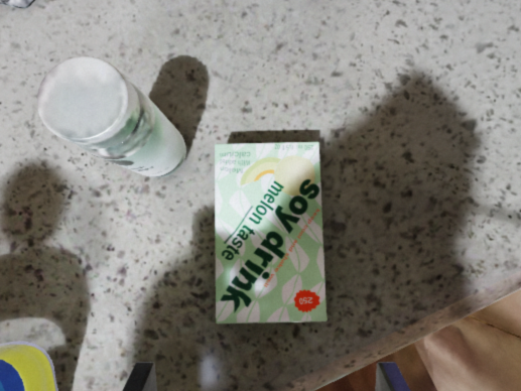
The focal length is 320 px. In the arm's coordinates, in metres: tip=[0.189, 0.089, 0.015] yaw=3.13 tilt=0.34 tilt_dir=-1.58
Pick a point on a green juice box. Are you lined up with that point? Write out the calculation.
Green juice box: at (279, 215)
Where the gripper would land: (263, 314)
Gap right in the image ≈ 0.009 m
Gap up in the image ≈ 0.064 m
Image right, in the arm's axes = (cos(yaw), sin(yaw)) = (cos(3.13), sin(3.13)) = (-1.000, 0.012)
Image up, in the arm's axes = (-sin(yaw), cos(yaw)) = (-0.012, -1.000)
Move = gap right * image right + gap up * image up = 0.009 * (-1.000, 0.012) + 0.064 * (-0.012, -1.000) = (-0.010, -0.064) m
New position = tip + move = (0.189, 0.089) + (-0.010, -0.064) = (0.179, 0.025) m
Length of the move = sqrt((-0.010)^2 + (-0.064)^2) = 0.065 m
Lined up (within 0.02 m)? 0.065 >= 0.02, so no
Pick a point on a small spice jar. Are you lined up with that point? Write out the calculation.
Small spice jar: at (140, 155)
Where the gripper would land: (263, 314)
Gap right in the image ≈ -0.065 m
Gap up in the image ≈ 0.094 m
Image right, in the arm's axes = (cos(yaw), sin(yaw)) = (cos(3.13), sin(3.13)) = (-1.000, 0.012)
Image up, in the arm's axes = (-sin(yaw), cos(yaw)) = (-0.012, -1.000)
Move = gap right * image right + gap up * image up = -0.065 * (-1.000, 0.012) + 0.094 * (-0.012, -1.000) = (0.064, -0.095) m
New position = tip + move = (0.189, 0.089) + (0.064, -0.095) = (0.253, -0.006) m
Length of the move = sqrt(0.064^2 + (-0.095)^2) = 0.115 m
Lined up (within 0.02 m)? 0.115 >= 0.02, so no
